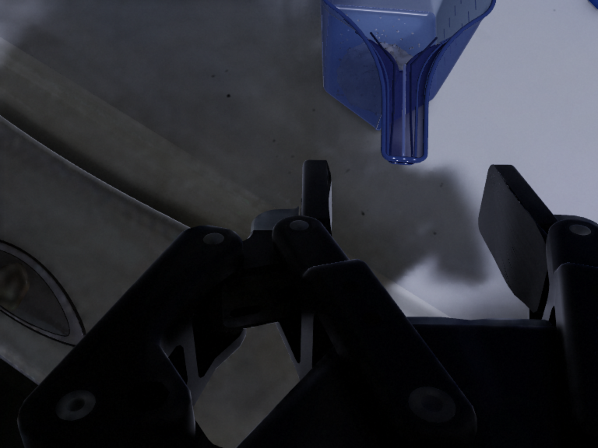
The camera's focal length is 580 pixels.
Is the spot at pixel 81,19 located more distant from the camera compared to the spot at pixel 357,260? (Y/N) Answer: Y
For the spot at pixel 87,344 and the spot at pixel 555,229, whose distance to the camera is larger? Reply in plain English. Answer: The spot at pixel 555,229 is the farther one.
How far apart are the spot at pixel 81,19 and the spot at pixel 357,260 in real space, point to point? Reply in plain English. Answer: Around 9.3 inches.
